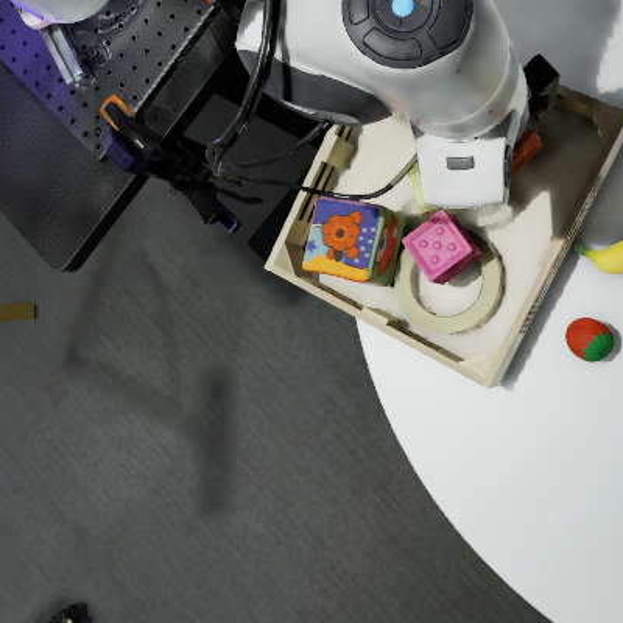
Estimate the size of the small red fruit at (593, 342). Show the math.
Actual size ≈ 4.9 cm
Endpoints: (571, 321), (607, 356)
Apparent size = √((607 − 571)² + (356 − 321)²) = 50 px
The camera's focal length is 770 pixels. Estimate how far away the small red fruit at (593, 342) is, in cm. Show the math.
Distance = focal length × actual size ÷ apparent size = 770 × 4.9 ÷ 50 = 75.5 cm
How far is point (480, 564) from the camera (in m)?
1.543
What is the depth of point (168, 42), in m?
0.902
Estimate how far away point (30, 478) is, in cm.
192.0
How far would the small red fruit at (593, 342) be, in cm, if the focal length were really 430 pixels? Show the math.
Distance = focal length × actual size ÷ apparent size = 430 × 4.9 ÷ 50 = 42.1 cm
